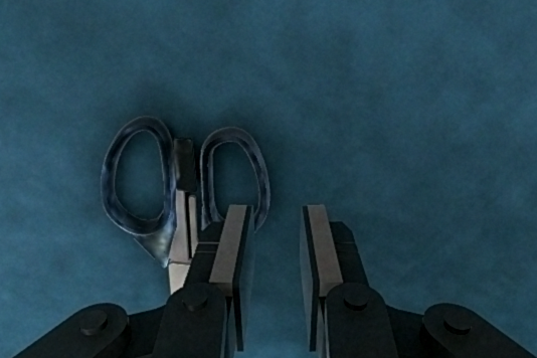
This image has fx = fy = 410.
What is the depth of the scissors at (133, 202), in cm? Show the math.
Physical span ≈ 3.1 cm
Edge pixels: (101, 200), (184, 206)
Span in pixels = sqrt((184 - 101)^2 + (206 - 200)^2) = 83 px
Depth = focal length * physical span / span in pixels = 410 * 3.1 / 83 = 15.3 cm
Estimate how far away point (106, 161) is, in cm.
14.6
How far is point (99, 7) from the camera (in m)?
0.13
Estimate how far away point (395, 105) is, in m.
0.15
